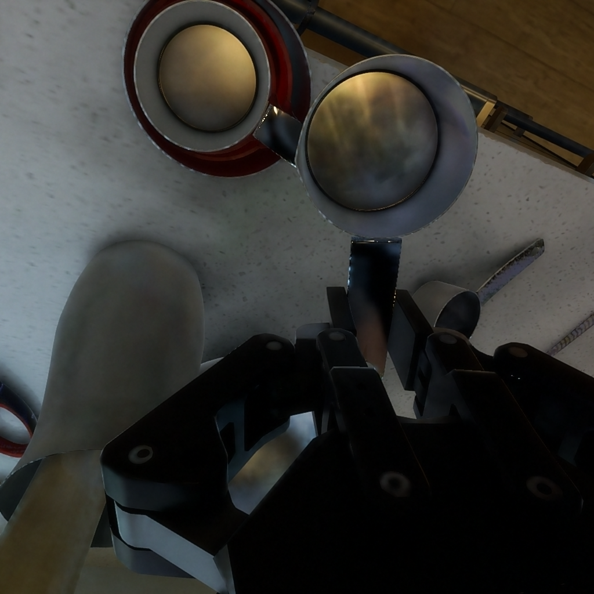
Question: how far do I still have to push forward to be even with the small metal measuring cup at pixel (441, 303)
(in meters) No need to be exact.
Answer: Looks like 0.13 m.

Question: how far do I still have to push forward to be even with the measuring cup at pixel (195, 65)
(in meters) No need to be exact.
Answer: Looks like 0.09 m.

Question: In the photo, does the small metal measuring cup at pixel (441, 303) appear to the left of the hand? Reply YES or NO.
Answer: NO.

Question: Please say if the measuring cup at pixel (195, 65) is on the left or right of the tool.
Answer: For the measuring cup at pixel (195, 65), it's left.

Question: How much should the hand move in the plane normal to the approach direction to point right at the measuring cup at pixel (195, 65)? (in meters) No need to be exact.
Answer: It's 0.07 m to the left and 0.09 m up in the gripper's frame.

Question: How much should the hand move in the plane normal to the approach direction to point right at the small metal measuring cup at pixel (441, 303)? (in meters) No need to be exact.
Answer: The alignment correction needed for the small metal measuring cup at pixel (441, 303) in the gripper's frame is 0.08 m to the right and 0.06 m down.

